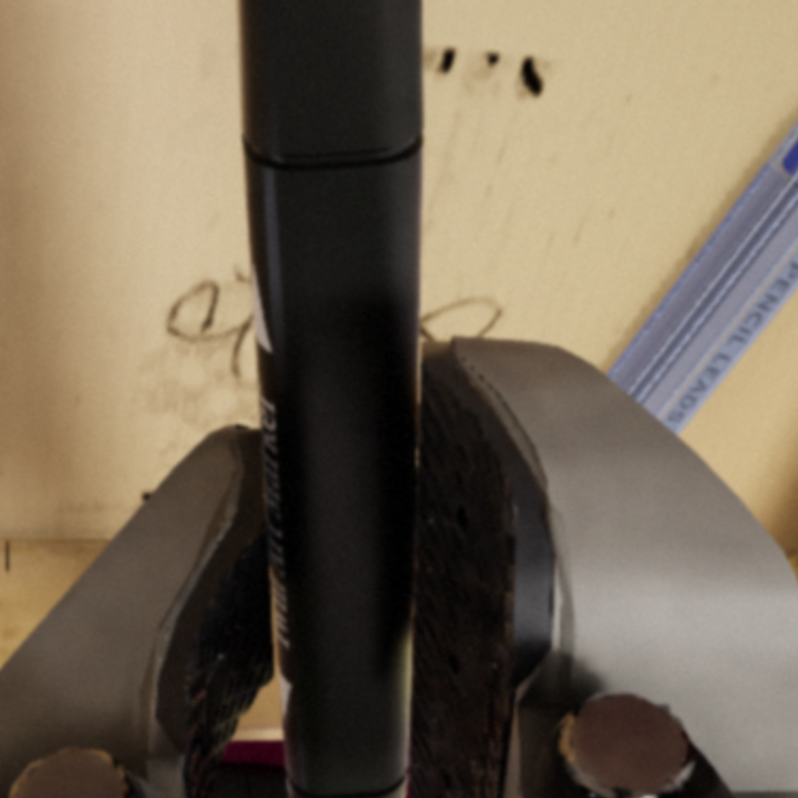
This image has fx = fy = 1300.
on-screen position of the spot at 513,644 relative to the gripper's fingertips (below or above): below
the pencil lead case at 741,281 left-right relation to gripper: right
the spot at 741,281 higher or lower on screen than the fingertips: higher
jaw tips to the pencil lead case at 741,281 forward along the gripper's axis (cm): 6.6
